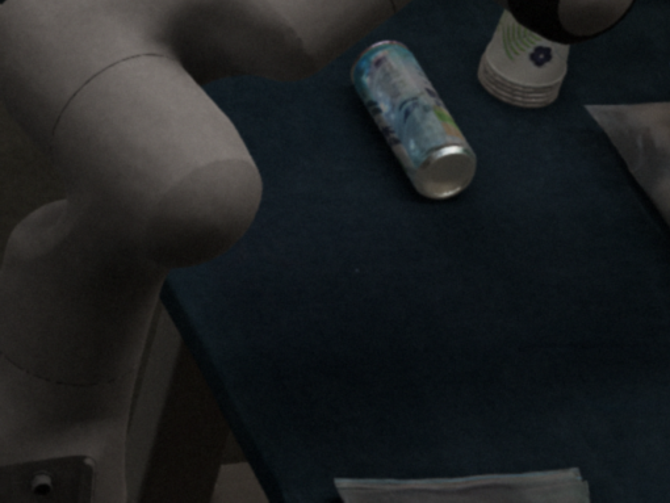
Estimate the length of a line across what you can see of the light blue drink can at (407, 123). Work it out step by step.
Physical size ≈ 5.4 cm
Opposite edges: (385, 137), (442, 102)
Apparent size = √((442 - 385)² + (137 - 102)²) = 67 px
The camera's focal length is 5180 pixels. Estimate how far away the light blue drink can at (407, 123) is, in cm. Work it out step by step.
Depth = focal length · physical size / apparent size = 5180 · 5.4 / 67 = 417.5 cm
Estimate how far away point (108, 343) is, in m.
3.604
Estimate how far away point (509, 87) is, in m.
4.309
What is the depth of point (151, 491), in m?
4.847
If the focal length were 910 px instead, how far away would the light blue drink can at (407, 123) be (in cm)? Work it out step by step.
Depth = focal length · physical size / apparent size = 910 · 5.4 / 67 = 73.3 cm
